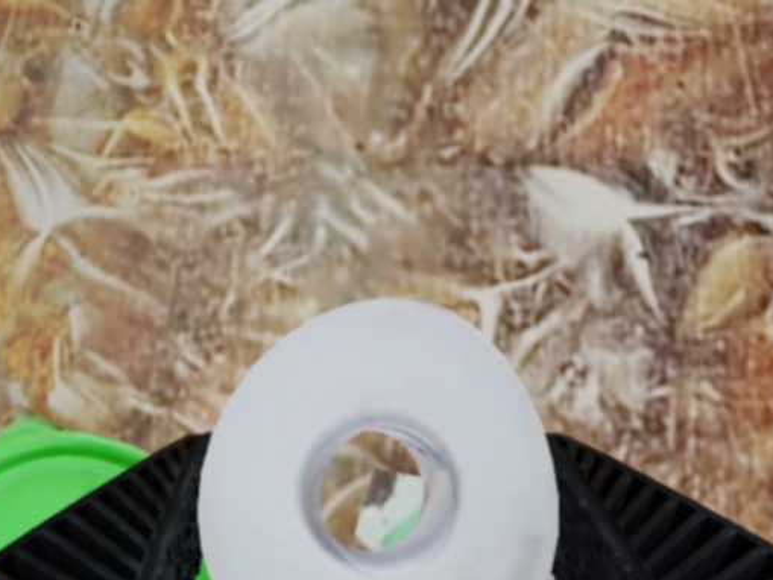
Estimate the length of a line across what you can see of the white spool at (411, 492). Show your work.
True span ~ 4.9 cm
Edges: (205, 561), (548, 447)
Span in pixels = sqrt((548 - 205)**2 + (561 - 447)**2) = 361 px
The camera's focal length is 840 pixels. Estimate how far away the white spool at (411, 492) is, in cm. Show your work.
Depth = focal length * true span / span in pixels = 840 * 4.9 / 361 = 11.4 cm
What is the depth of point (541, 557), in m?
0.114
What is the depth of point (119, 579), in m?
0.099
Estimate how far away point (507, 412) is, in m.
0.115
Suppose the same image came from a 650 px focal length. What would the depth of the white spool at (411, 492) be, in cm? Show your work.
Depth = focal length * true span / span in pixels = 650 * 4.9 / 361 = 8.8 cm
